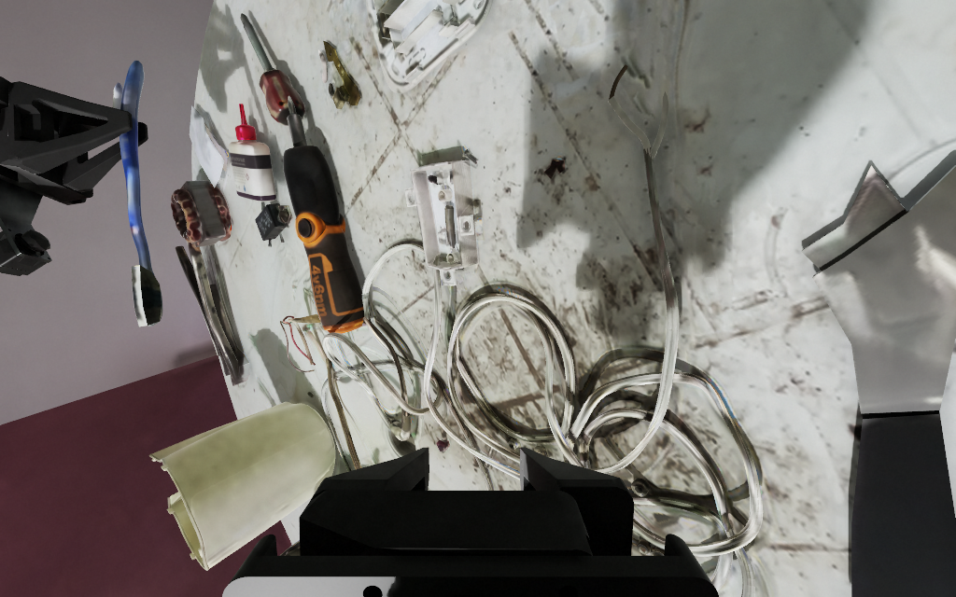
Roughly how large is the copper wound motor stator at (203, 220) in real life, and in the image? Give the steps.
True size ≈ 9.4 cm
Edge pixels: (190, 181), (211, 245)
Size in pixels = √((211 − 190)² + (245 − 181)²) = 67 px
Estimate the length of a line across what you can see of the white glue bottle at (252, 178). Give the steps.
True size ≈ 6.6 cm
Edge pixels: (247, 139), (256, 201)
Size in pixels = √((256 − 247)² + (201 − 139)²) = 63 px
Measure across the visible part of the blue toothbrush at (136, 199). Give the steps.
True size ≈ 20.9 cm
Edge pixels: (126, 75), (147, 325)
Size in pixels = √((147 − 126)² + (325 − 75)²) = 251 px
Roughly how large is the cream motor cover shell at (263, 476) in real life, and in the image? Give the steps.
True size ≈ 21.9 cm
Edge pixels: (173, 514), (335, 447)
Size in pixels = √((335 − 173)² + (514 − 447)²) = 175 px
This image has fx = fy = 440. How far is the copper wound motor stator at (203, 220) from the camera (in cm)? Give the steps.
Distance from the camera = focal length × true size / size in pixels = 440 × 9.4 / 67 = 61.7 cm
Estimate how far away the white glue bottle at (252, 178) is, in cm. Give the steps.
Distance from the camera = focal length × true size / size in pixels = 440 × 6.6 / 63 = 46.1 cm
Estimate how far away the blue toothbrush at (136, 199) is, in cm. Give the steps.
Distance from the camera = focal length × true size / size in pixels = 440 × 20.9 / 251 = 36.6 cm
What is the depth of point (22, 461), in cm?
113.7
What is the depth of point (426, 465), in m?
0.182
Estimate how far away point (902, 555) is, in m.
0.181
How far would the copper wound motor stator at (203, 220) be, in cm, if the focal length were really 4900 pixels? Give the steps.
Distance from the camera = focal length × true size / size in pixels = 4900 × 9.4 / 67 = 687.5 cm
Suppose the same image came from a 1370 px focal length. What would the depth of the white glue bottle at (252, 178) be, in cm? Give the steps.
Distance from the camera = focal length × true size / size in pixels = 1370 × 6.6 / 63 = 143.5 cm
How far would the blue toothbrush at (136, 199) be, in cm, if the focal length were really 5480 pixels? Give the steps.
Distance from the camera = focal length × true size / size in pixels = 5480 × 20.9 / 251 = 456.3 cm
